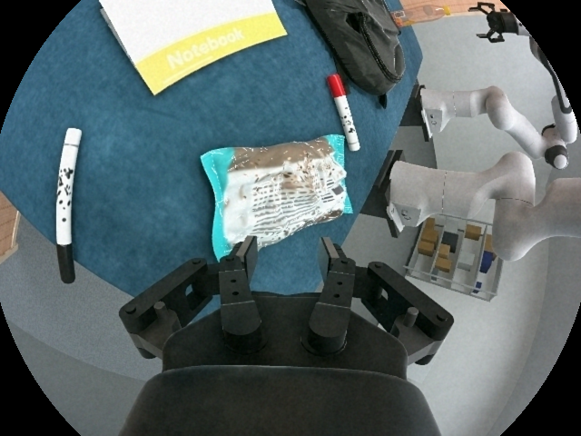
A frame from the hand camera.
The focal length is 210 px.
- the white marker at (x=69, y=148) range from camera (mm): 97
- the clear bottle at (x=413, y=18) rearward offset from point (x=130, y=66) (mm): 254
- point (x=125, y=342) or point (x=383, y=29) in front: point (x=383, y=29)
